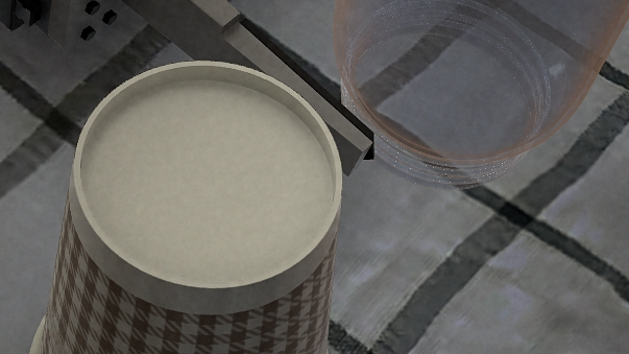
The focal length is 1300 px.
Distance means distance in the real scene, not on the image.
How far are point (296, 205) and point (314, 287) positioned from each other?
0.016 meters

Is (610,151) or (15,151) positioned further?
(610,151)

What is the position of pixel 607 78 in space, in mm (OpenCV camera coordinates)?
(87, -29, 386)

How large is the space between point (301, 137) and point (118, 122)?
0.035m

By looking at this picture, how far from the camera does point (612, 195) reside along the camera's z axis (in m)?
0.360

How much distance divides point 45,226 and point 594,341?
5.74 inches

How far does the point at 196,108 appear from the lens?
0.248 m

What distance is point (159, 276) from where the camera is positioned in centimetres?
22.3

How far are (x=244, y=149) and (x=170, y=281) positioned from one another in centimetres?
3.4

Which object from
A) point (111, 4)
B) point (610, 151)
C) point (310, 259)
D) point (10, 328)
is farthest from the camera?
point (610, 151)

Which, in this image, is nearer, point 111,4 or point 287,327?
point 287,327

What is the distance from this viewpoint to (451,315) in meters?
0.336

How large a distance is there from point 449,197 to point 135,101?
13.2 cm

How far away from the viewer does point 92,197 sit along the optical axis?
0.770ft

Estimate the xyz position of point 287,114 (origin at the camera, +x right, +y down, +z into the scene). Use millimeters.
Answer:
(-5, -12, 251)

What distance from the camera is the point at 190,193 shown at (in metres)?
0.238

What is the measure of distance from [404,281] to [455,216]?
0.026m

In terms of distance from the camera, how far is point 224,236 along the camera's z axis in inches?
9.22

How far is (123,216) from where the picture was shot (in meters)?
0.234

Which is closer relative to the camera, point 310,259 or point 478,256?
point 310,259

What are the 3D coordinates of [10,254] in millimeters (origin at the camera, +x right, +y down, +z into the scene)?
(-77, 20, 328)

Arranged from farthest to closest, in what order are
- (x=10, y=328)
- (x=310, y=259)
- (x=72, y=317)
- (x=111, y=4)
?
(x=111, y=4) > (x=10, y=328) > (x=72, y=317) > (x=310, y=259)

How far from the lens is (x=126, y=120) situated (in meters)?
0.245
